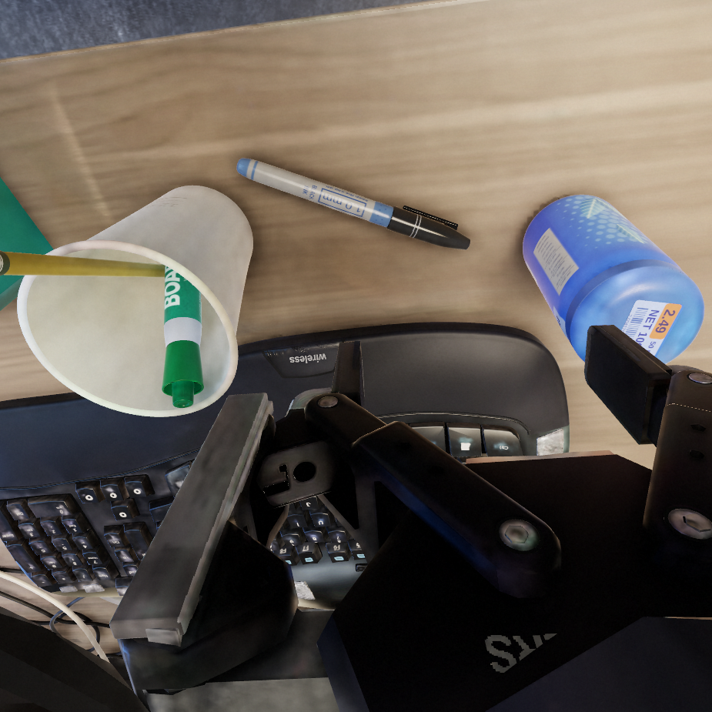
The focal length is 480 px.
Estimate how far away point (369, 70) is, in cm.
24.1
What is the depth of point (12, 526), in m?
0.39
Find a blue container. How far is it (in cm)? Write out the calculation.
Pixel: (569, 235)
Opposite edges: (534, 217), (675, 357)
Apparent size = sqrt((675 - 534)**2 + (357 - 217)**2) = 199 px
True size ~ 10.2 cm
Depth = focal length * true size / apparent size = 480 * 10.2 / 199 = 24.6 cm
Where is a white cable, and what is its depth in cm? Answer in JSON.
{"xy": [95, 644], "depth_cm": 53.8}
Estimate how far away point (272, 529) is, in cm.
11.0
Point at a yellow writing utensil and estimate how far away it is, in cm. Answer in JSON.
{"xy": [75, 265], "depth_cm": 17.4}
